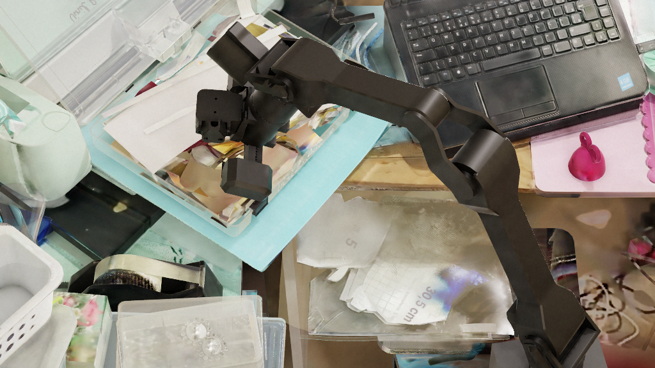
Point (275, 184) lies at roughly 196 cm from the camera.
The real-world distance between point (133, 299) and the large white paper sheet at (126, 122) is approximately 27 cm.
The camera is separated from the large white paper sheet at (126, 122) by 198 cm.
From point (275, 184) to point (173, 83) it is 21 cm.
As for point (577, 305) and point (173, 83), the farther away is point (173, 83).
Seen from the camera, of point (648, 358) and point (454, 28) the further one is point (648, 358).
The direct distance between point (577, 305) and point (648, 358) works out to 102 cm.
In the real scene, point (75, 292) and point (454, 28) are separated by 67 cm, point to point.
